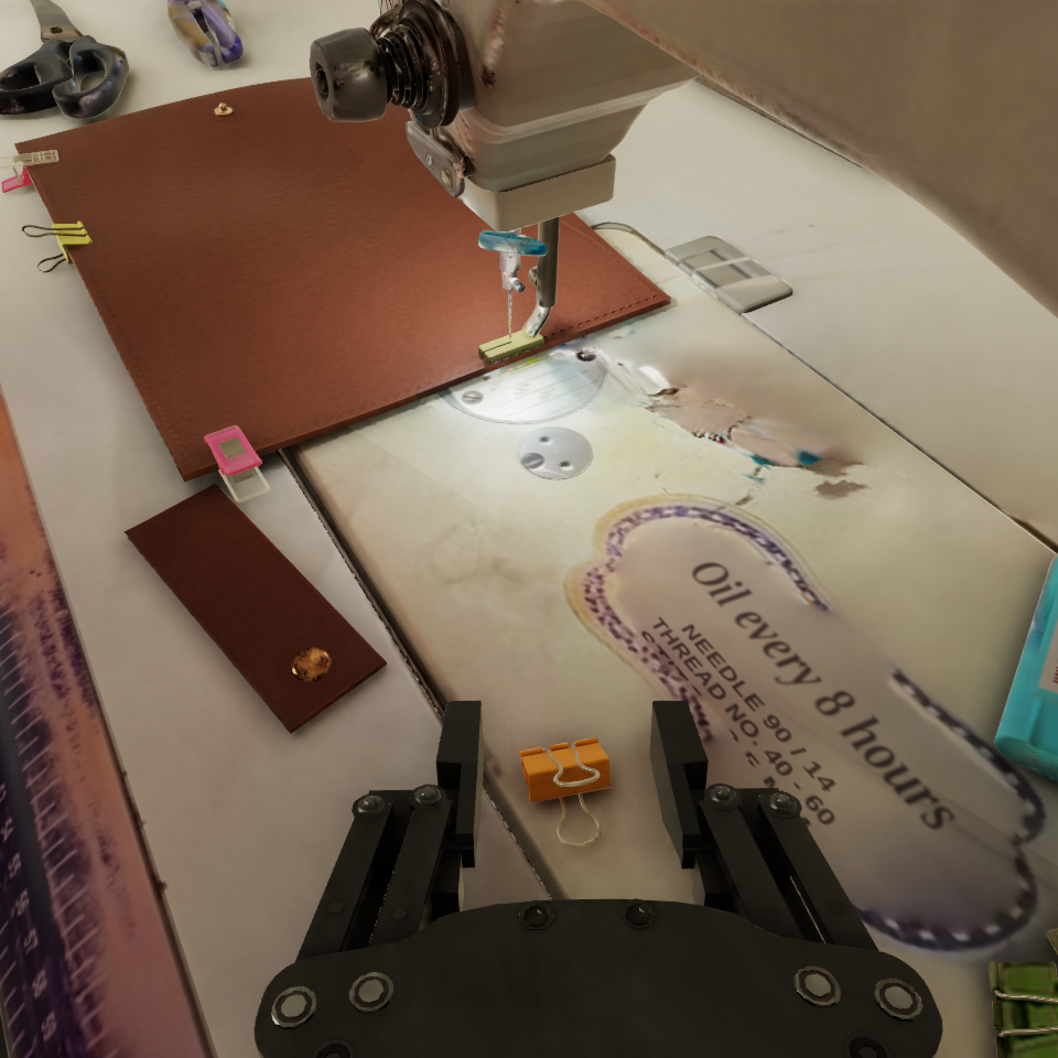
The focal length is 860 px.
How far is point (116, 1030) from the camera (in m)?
0.173
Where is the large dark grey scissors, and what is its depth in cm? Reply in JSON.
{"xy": [20, 77], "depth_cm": 46.6}
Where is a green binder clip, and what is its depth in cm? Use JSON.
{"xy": [1038, 1002], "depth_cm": 16.4}
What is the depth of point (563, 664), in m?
0.225
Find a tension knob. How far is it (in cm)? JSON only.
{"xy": [343, 68], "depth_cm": 17.2}
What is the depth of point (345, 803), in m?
0.201
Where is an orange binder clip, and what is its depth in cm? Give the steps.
Location: (547, 774)
Edges: (561, 744), (581, 847)
Size in the image = sqrt((581 - 561)^2 + (847 - 744)^2) = 105 px
Actual size ≈ 2.4 cm
Distance = focal length * actual size / size in the image = 860 * 2.4 / 105 = 19.7 cm
